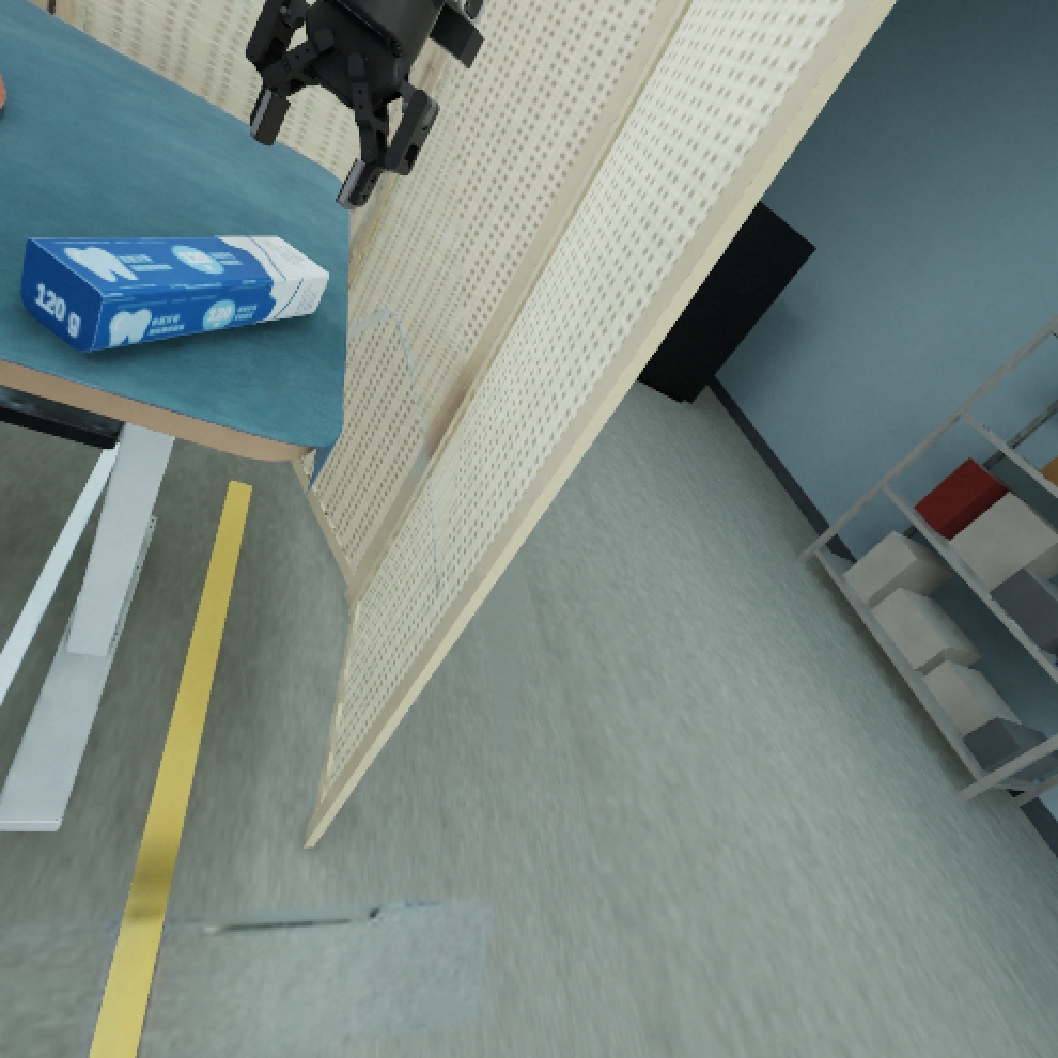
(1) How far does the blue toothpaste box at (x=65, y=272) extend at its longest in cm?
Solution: 22.1
